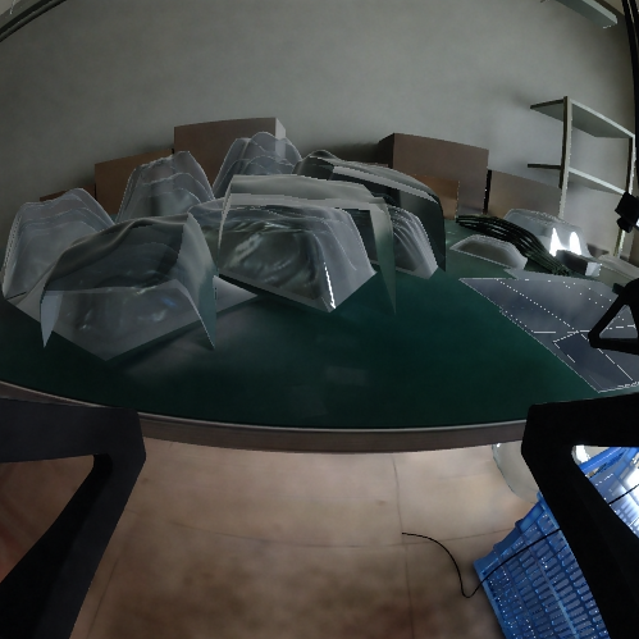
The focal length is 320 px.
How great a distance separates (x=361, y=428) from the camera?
0.577ft

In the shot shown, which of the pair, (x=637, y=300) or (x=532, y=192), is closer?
(x=637, y=300)

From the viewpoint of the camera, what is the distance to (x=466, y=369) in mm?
232

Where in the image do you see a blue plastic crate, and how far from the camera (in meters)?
(497,548), 0.557 meters

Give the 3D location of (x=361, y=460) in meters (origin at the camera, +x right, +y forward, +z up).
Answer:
(0.147, 1.012, -0.487)

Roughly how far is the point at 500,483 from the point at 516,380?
37.98 inches

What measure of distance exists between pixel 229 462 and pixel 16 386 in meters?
0.912

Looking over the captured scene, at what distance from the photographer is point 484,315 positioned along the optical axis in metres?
0.328

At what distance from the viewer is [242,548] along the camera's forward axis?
2.268ft

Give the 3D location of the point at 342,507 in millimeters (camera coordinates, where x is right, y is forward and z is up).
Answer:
(71, 837, -569)

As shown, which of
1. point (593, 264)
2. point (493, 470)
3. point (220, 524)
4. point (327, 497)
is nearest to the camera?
point (593, 264)

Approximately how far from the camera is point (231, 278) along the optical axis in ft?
1.343

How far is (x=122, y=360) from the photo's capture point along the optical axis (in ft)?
0.736

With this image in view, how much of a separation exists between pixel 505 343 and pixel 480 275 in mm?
240

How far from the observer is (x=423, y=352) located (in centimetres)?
25.4

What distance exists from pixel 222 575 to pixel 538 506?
778 millimetres

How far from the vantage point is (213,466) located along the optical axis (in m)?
0.950

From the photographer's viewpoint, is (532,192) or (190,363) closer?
(190,363)
